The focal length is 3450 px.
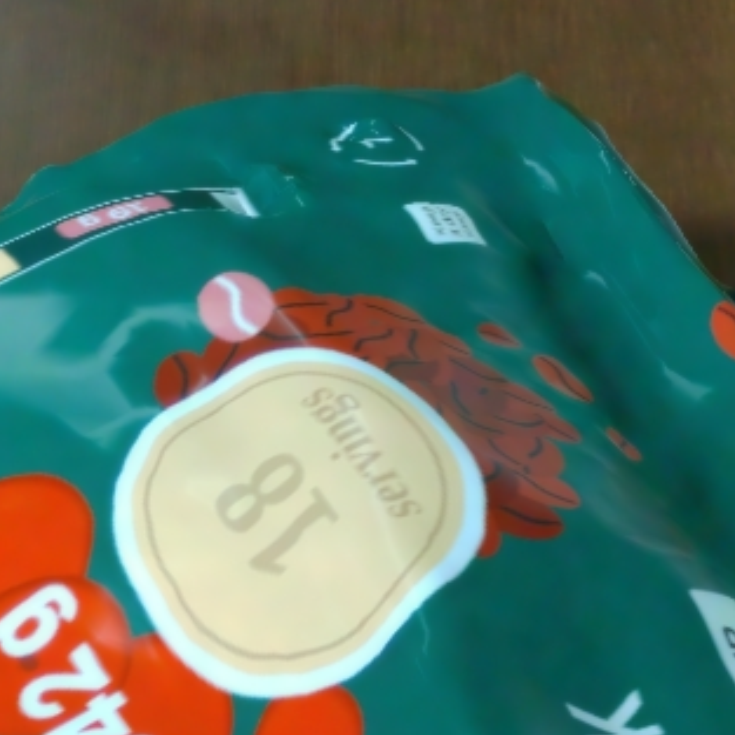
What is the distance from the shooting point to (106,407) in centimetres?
44.3

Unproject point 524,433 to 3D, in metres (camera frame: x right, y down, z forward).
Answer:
(0.020, 0.008, 0.428)

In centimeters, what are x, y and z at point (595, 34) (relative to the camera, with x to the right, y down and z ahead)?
(4.0, -5.9, 61.0)

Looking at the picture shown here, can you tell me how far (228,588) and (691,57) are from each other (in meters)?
0.219

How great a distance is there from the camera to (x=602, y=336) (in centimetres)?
46.9

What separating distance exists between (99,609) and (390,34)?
0.687ft

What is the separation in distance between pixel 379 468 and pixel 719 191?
0.180 meters

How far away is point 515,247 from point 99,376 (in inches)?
2.58

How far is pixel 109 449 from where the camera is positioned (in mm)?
437

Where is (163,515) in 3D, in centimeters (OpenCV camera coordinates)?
(-2.5, 1.8, 42.6)

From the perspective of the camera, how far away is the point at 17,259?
0.469m

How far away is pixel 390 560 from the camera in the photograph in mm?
401

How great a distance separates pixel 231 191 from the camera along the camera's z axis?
0.485m

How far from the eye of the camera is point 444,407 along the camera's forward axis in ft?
1.403

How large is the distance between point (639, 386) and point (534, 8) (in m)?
0.168

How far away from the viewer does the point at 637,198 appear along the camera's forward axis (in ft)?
1.563

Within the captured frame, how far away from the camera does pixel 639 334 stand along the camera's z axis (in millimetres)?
468
